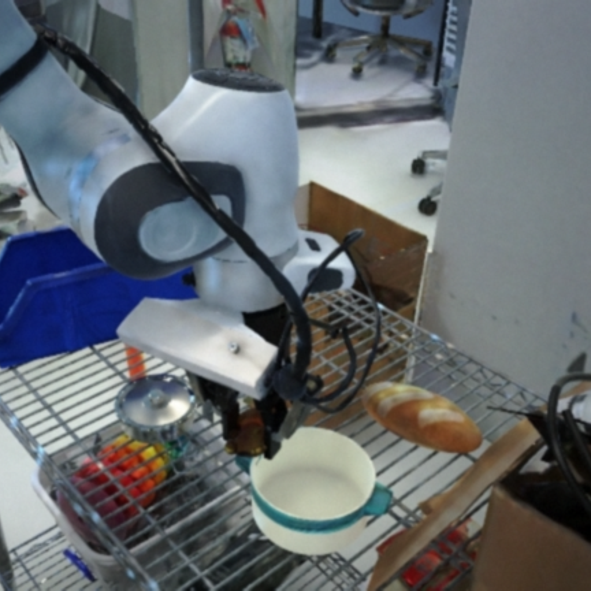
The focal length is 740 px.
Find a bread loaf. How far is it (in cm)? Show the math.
Position in the image: (400, 401)
Opposite edges: (362, 394), (482, 441)
Span in pixels = √((482 - 362)² + (441 - 394)²) = 129 px
Physical span ≈ 14.1 cm
Distance = focal length × physical span / span in pixels = 740 × 14.1 / 129 = 80.9 cm
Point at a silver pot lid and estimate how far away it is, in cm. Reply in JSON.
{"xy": [133, 408], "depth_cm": 86.1}
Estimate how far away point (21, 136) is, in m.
0.546
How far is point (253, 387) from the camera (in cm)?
52.2
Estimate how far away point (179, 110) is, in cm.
50.7
